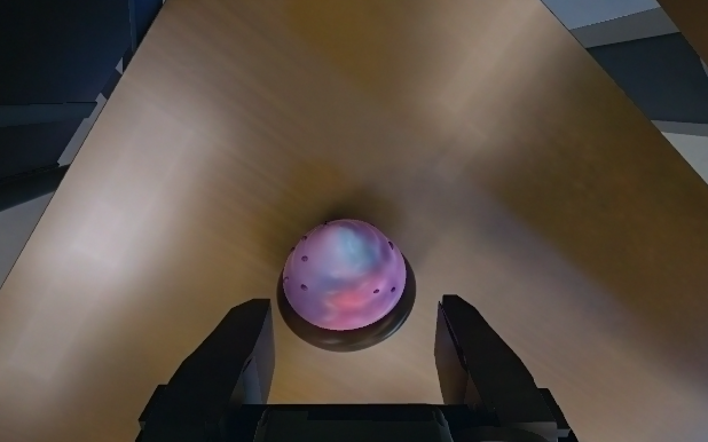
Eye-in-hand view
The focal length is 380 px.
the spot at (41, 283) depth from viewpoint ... 5.9 in
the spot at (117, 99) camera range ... 5.2 in
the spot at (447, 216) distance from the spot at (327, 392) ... 4.0 in
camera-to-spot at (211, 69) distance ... 5.3 in
